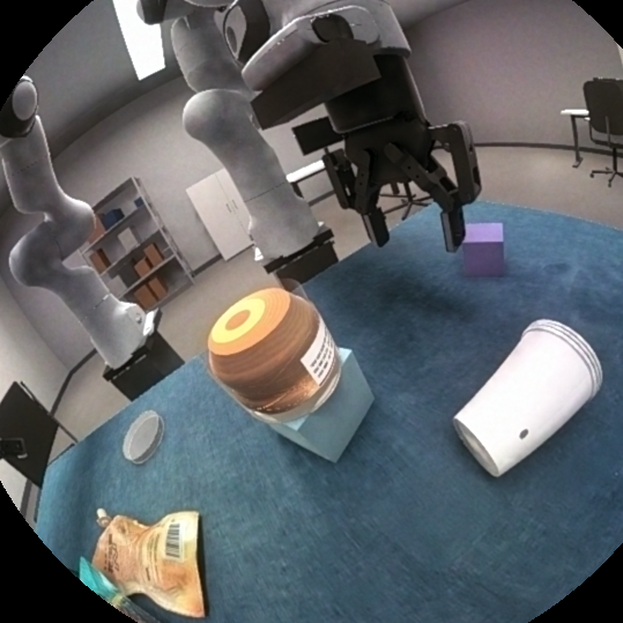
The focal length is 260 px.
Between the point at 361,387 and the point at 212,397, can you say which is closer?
the point at 361,387

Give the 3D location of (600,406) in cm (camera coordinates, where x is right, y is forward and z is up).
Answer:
(21.3, 10.0, -7.8)

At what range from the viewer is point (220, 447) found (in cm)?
24.3

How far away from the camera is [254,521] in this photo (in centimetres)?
16.6

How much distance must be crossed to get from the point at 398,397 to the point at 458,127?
0.213 meters

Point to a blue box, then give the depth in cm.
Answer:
(336, 427), 18.2 cm

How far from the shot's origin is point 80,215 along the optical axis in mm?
404

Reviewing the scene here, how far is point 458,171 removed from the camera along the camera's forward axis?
140 millimetres

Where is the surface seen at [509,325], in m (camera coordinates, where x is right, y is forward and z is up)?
(0.190, 0.203, -0.016)

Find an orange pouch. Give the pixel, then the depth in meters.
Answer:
(171,542), 0.150 meters

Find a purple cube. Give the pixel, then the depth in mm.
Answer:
(481,242), 240 mm

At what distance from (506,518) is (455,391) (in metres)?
0.114

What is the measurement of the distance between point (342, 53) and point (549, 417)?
220 mm

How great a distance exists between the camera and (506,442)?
0.101m

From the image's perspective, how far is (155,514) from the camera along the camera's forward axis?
192 millimetres

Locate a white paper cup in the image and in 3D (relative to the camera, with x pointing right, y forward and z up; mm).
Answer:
(540, 395), at (124, 100, -50)

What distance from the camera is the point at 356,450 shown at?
18.9 cm

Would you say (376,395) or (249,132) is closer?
(376,395)

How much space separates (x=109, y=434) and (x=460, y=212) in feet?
1.938

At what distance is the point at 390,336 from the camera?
26.9 centimetres

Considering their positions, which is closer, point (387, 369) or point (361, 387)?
point (361, 387)
